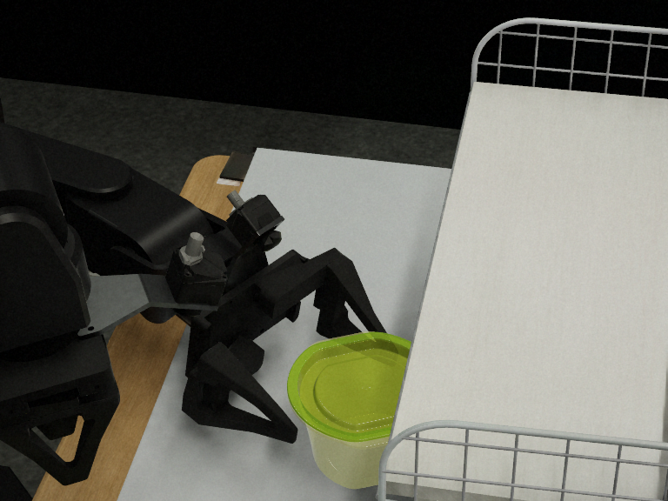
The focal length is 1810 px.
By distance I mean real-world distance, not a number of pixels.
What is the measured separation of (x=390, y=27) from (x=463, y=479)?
1362 millimetres

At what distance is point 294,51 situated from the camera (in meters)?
2.255

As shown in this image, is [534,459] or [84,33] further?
[84,33]

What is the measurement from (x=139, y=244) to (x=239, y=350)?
101 mm

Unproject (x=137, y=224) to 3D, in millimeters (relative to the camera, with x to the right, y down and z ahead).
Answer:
(-138, -18, 1269)

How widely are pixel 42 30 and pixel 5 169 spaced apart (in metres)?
1.477

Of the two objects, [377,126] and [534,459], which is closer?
[534,459]

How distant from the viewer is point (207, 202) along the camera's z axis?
149.7cm

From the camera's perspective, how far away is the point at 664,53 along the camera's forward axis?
85.09 inches

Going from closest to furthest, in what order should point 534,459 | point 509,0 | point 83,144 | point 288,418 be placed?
point 534,459 < point 288,418 < point 509,0 < point 83,144

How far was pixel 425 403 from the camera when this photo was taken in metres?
0.978

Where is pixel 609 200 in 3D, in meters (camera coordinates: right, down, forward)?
(0.171, -0.031, 1.120)

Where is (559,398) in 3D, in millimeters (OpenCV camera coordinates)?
(123, 81, 980)

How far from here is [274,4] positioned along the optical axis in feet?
7.302

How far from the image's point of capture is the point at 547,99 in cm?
121.0

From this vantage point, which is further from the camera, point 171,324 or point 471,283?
point 171,324

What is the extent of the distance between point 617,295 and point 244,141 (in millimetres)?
1642

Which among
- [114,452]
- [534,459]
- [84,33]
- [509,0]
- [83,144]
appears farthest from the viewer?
[83,144]

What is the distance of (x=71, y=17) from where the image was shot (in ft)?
7.511

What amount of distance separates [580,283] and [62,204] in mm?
434

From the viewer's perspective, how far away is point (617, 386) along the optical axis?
38.90 inches

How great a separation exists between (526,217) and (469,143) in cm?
8.5

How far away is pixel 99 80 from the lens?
7.700 feet
